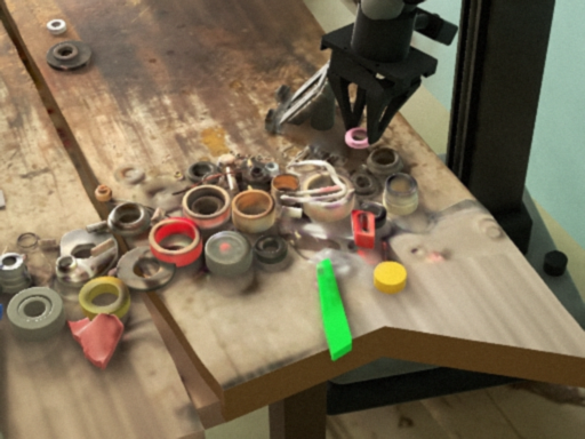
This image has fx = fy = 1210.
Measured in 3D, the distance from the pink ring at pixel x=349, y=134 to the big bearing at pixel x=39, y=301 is 0.4 m.
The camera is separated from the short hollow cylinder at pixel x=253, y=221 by 1.2 m.
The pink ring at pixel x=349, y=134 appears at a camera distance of 1.2 m.
